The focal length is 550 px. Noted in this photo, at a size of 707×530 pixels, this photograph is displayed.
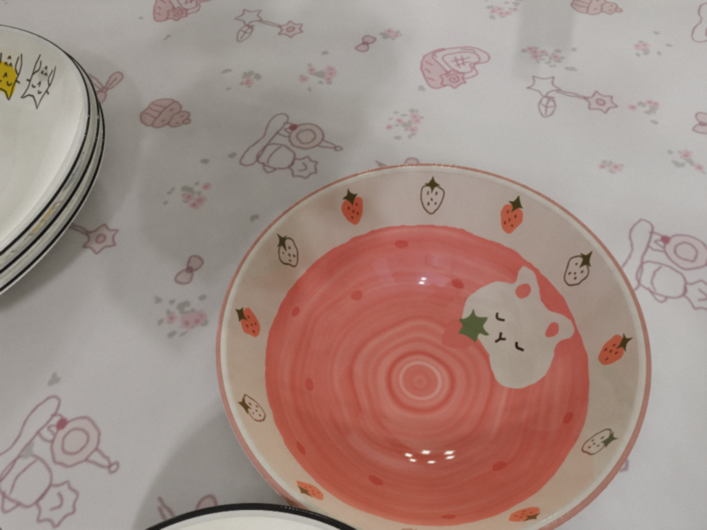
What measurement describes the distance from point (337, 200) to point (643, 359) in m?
0.108

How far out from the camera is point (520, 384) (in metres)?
0.197

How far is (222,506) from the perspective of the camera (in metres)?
0.136

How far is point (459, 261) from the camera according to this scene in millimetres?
215

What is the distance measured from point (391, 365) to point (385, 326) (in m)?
0.016

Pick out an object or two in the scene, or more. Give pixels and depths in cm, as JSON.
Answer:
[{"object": "pink strawberry bowl", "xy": [331, 317], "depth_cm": 21.3}]

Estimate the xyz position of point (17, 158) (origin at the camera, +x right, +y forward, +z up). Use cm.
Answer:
(-16.9, 28.0, 5.4)

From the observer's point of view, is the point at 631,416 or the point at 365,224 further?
the point at 365,224

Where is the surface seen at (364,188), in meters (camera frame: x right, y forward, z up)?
(0.004, 0.198, 0.027)

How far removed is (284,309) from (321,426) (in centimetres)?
4.3

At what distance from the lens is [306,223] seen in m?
0.195

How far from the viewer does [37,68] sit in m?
0.294

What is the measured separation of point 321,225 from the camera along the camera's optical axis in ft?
0.654

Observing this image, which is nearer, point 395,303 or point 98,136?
point 395,303

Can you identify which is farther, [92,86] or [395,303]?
[92,86]

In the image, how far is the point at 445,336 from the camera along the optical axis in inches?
8.42

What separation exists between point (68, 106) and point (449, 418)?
9.26 inches

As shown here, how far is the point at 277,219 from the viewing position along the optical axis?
18.7 centimetres
